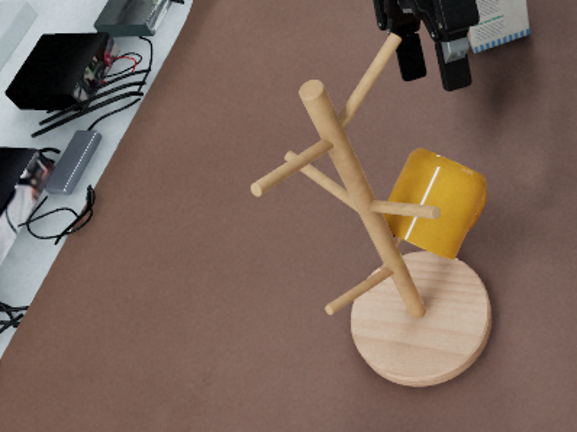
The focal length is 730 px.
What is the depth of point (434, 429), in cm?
64.7
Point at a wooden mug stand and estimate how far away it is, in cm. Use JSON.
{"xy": [437, 297], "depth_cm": 69.5}
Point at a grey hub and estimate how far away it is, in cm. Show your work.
Pixel: (73, 164)
Edges: (55, 194), (92, 130)
Size in the image = sqrt((92 - 55)^2 + (194 - 130)^2) = 74 px
Real size ≈ 10.3 cm
Depth = focal length * real size / size in the image = 730 * 10.3 / 74 = 101.6 cm
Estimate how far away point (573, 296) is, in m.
0.68
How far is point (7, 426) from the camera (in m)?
0.78
